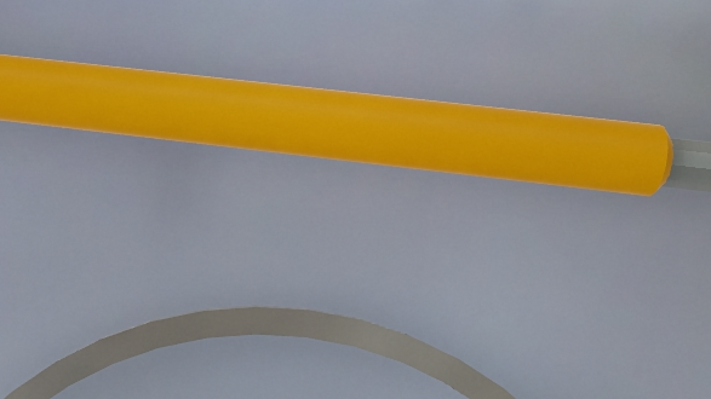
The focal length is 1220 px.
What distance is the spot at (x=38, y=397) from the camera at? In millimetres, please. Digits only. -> 129
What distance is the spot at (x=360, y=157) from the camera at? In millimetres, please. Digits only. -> 126
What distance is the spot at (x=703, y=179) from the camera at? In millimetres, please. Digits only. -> 129
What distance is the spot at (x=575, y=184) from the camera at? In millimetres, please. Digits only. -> 129
